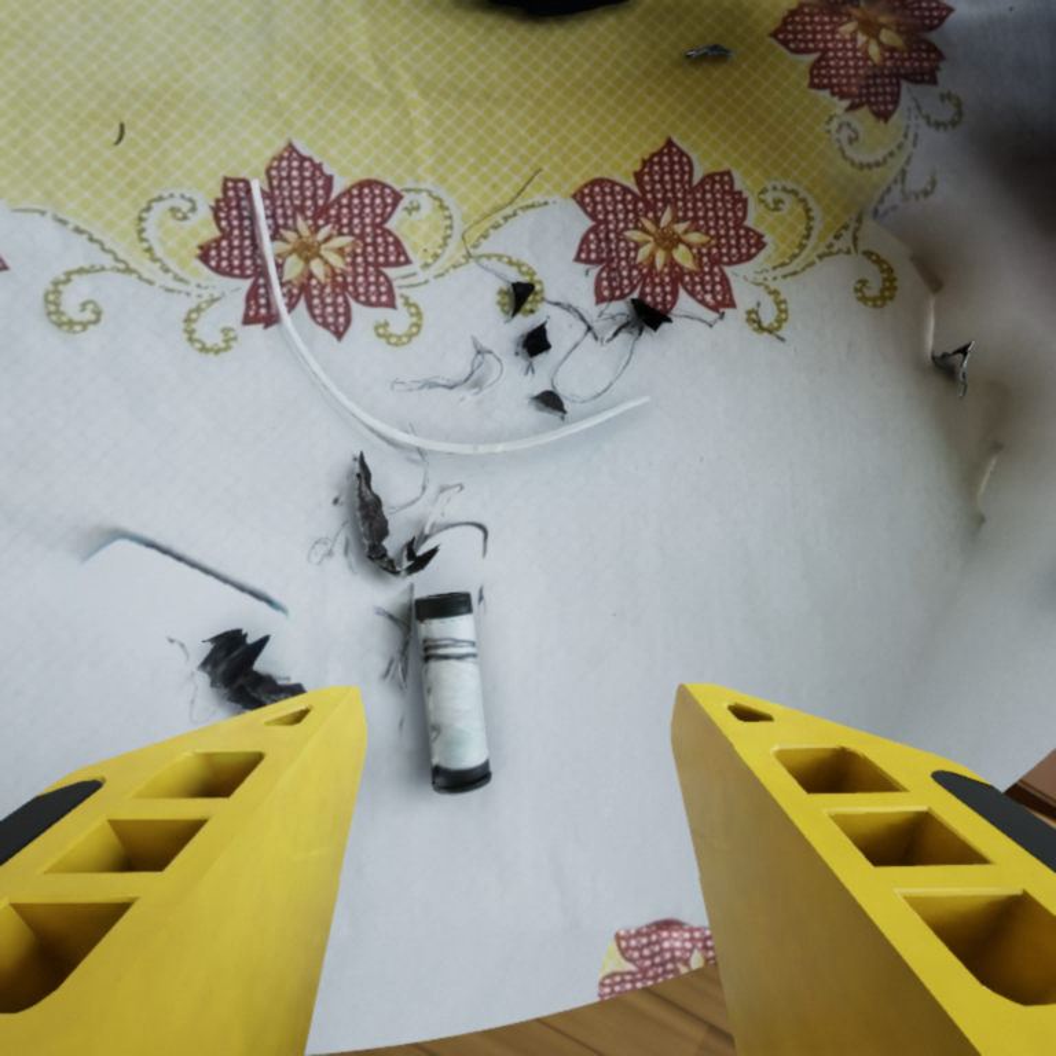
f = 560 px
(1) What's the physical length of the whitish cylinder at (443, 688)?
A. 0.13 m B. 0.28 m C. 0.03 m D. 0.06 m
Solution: D
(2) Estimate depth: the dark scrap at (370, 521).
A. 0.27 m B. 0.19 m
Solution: B
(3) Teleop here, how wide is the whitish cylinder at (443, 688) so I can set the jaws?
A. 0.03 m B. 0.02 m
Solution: B
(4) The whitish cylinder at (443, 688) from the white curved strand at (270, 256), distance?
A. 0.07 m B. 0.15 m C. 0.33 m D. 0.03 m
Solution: B
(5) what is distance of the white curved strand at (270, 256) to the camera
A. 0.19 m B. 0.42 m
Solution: A
